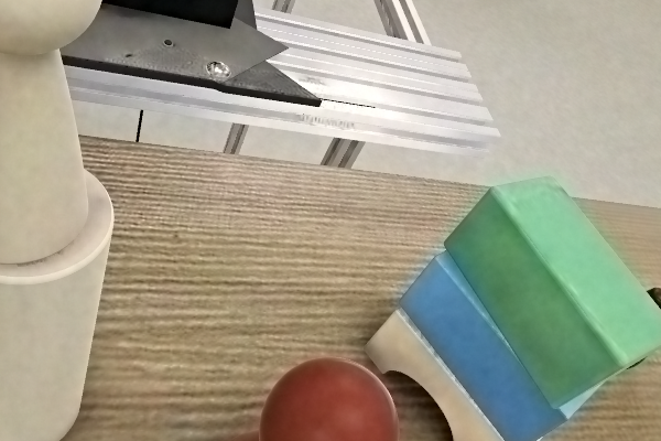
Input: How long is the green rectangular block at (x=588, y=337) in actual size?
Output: 5.7 cm
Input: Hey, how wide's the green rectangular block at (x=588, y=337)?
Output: 3.9 cm
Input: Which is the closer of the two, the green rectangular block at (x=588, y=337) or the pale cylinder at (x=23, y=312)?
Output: the pale cylinder
